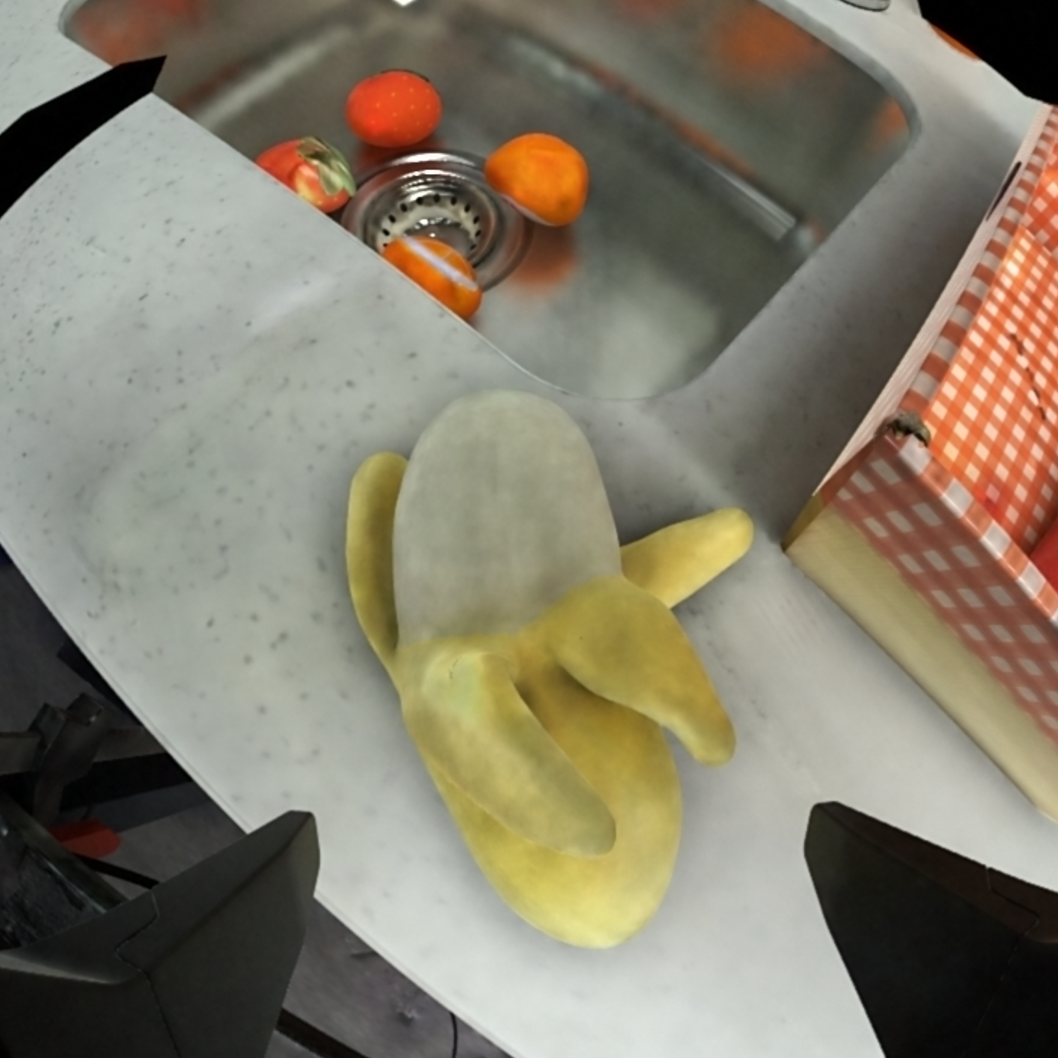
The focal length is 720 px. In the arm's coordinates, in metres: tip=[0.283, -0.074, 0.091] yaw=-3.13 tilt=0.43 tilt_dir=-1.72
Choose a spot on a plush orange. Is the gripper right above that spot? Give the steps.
Plush orange: at (543, 176)
Going straight down, the gripper lands at: (561, 838)
Error right in the image ≈ 0.022 m (as if seen from straight overhead; perspective puts the point's pixel left of the landing spot)
Error up in the image ≈ 0.291 m
Image right, in the arm's axes = (cos(yaw), sin(yaw)) = (cos(-3.13), sin(-3.13)) = (-1.000, -0.012)
Image up, in the arm's axes = (-sin(yaw), cos(yaw)) = (0.012, -1.000)
Move = error right * image right + error up * image up = 0.022 * (-1.000, -0.012) + 0.291 * (0.012, -1.000) = (-0.019, -0.291) m
New position = tip + move = (0.283, -0.074) + (-0.019, -0.291) = (0.264, -0.365) m
Distance to move = sqrt((-0.019)^2 + (-0.291)^2) = 0.292 m
Lined up (within 0.02 m)? 0.292 >= 0.02, so no
